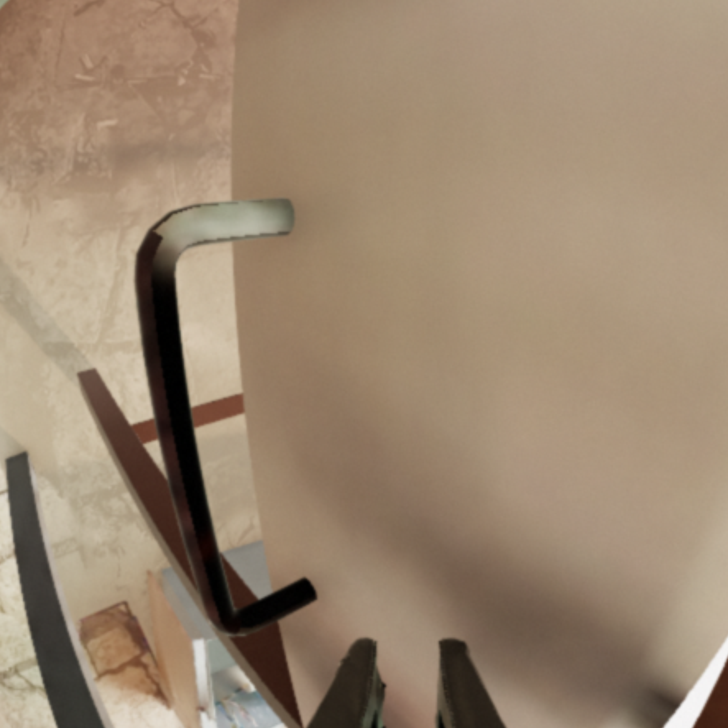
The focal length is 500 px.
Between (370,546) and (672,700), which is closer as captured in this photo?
(672,700)

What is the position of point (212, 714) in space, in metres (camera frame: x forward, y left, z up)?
(0.851, 0.350, -0.733)

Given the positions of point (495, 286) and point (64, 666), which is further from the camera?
point (64, 666)

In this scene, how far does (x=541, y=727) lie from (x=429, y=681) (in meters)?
0.03

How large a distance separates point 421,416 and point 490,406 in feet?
0.05

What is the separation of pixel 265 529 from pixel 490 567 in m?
0.10

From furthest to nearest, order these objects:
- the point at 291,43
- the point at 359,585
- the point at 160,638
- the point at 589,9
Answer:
the point at 160,638, the point at 359,585, the point at 291,43, the point at 589,9

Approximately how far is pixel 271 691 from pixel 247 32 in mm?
315

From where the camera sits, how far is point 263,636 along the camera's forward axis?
29.3cm

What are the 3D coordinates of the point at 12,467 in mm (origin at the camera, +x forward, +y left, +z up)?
(681, 594, -150)

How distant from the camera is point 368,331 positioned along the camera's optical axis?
0.09 meters

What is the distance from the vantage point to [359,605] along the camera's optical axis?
4.63 inches

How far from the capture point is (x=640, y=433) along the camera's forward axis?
0.170 feet

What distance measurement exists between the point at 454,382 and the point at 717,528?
0.142 feet

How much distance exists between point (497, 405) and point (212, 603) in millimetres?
93

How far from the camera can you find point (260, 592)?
0.95m

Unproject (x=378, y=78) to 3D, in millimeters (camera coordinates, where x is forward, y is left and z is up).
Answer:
(74, -1, 48)

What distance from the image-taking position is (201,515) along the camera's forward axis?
106 mm

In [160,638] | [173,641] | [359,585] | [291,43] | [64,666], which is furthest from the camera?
[160,638]

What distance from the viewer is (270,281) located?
115 millimetres

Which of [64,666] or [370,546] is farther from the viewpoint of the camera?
[64,666]

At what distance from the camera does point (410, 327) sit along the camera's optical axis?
80mm

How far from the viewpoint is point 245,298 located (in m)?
0.13
